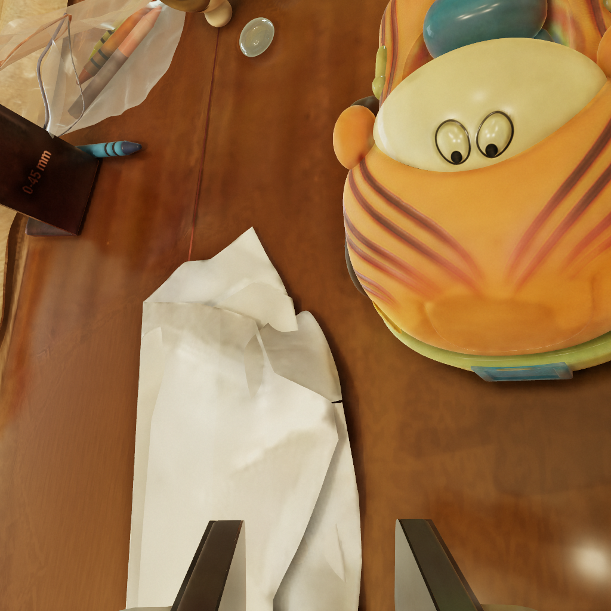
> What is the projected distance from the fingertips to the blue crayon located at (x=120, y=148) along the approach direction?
Approximately 17.0 cm.
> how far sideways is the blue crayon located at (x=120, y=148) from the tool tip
10.4 cm left.
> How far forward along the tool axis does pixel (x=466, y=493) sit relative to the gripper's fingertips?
Approximately 4.0 cm.
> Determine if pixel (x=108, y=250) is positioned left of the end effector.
Yes.
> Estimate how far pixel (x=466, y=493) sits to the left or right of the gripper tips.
4.4 cm right.
